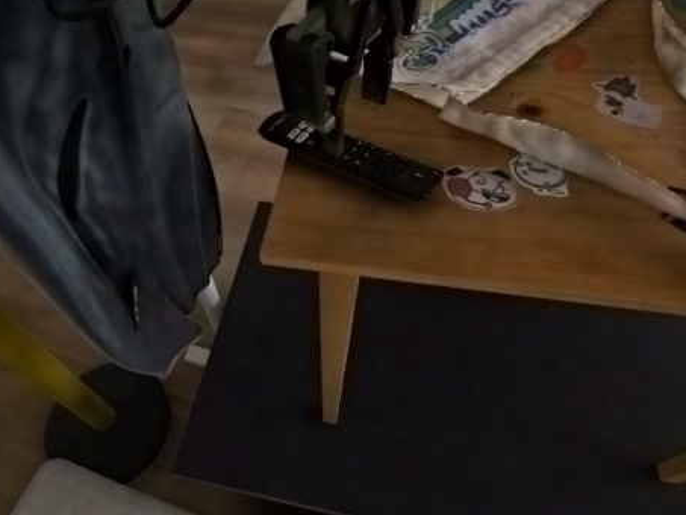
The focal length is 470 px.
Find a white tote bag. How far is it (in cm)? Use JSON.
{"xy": [447, 74], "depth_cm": 44.3}
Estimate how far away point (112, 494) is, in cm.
75.4
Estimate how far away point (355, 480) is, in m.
0.735
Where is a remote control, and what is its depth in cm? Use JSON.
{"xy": [408, 176], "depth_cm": 35.8}
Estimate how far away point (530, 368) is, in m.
0.811
